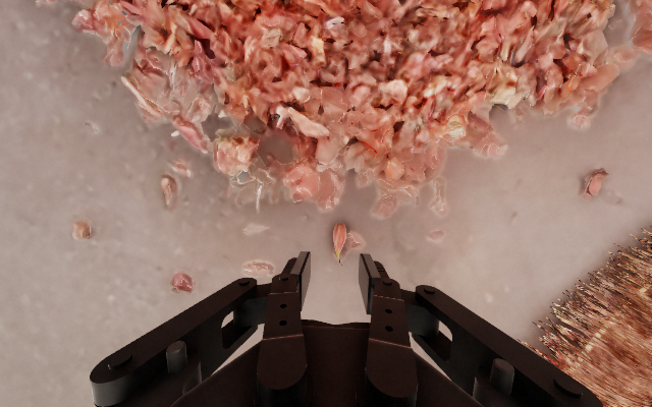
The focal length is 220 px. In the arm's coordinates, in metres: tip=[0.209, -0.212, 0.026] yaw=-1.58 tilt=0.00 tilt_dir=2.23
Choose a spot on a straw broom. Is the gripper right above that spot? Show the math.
Straw broom: pixel (620, 334)
Where the gripper would land: (334, 244)
Offset right in the picture ≈ 0.237 m
Offset up in the picture ≈ -0.060 m
Picture right, in the arm's axes = (cos(yaw), sin(yaw)) = (cos(-1.58), sin(-1.58)) = (-0.009, -1.000)
Picture up, in the arm's axes = (-sin(yaw), cos(yaw)) = (1.000, -0.009)
Move = offset right × picture right + offset up × picture up = 0.237 × (-0.009, -1.000) + (-0.060) × (1.000, -0.009) = (-0.062, -0.236) m
New position = tip + move = (0.209, -0.212) + (-0.062, -0.236) = (0.147, -0.448) m
Length of the move = √((-0.062)² + (-0.236)²) = 0.244 m
Lined up (within 0.02 m)? 0.244 ≥ 0.02, so no
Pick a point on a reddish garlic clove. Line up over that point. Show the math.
Reddish garlic clove: pixel (341, 229)
Where the gripper would land: (334, 244)
Offset right in the picture ≈ 0.006 m
Offset up in the picture ≈ 0.015 m
Picture right, in the arm's axes = (cos(yaw), sin(yaw)) = (cos(-1.58), sin(-1.58)) = (-0.009, -1.000)
Picture up, in the arm's axes = (-sin(yaw), cos(yaw)) = (1.000, -0.009)
Move = offset right × picture right + offset up × picture up = 0.006 × (-0.009, -1.000) + 0.015 × (1.000, -0.009) = (0.015, -0.006) m
New position = tip + move = (0.209, -0.212) + (0.015, -0.006) = (0.224, -0.218) m
Length of the move = √(0.015² + (-0.006)²) = 0.016 m
Lined up before the move (within 0.02 m)? 0.016 < 0.02, so yes
